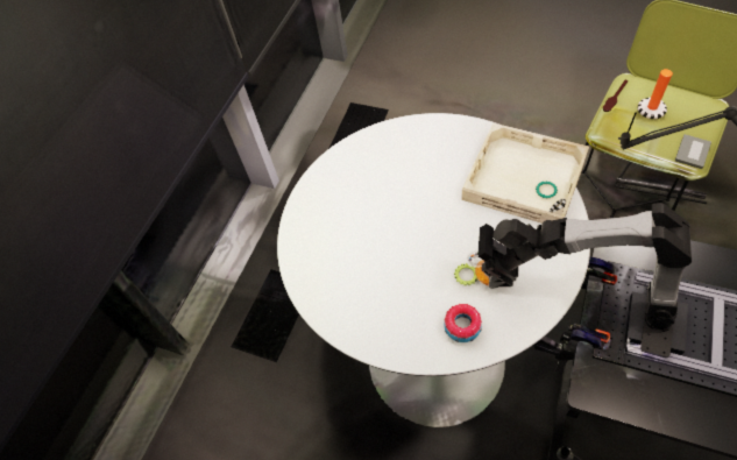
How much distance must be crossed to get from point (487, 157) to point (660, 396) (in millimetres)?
827

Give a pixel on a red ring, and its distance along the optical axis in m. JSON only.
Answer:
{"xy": [474, 326], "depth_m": 1.487}

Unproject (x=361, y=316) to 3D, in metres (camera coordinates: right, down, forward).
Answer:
(-0.019, 0.235, 1.601)

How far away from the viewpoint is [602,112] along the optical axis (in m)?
2.307

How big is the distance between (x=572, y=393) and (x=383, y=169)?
2.811ft

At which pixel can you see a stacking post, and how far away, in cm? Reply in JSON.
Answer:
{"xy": [658, 108], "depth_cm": 225.3}

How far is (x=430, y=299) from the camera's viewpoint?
1603mm

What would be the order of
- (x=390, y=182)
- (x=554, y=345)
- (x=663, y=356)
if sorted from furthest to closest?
(x=390, y=182) > (x=554, y=345) > (x=663, y=356)

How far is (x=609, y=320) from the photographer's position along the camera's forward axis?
160.9cm

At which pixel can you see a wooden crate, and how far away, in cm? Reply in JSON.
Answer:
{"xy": [518, 165], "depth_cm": 181.3}

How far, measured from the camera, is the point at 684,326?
60.88 inches

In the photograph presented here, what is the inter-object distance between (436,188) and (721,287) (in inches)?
33.21

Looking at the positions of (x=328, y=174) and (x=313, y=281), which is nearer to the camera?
(x=313, y=281)

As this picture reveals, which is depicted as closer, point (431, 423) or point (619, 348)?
point (619, 348)

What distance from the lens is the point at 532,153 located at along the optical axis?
1834mm

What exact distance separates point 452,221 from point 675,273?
24.33 inches

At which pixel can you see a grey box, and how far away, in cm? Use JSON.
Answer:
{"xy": [686, 153], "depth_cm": 213.4}

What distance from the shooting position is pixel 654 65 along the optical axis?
2325 millimetres

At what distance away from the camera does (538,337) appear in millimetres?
1507

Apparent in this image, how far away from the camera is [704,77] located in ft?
7.394

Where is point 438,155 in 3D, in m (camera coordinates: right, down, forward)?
(0.224, -0.239, 1.879)
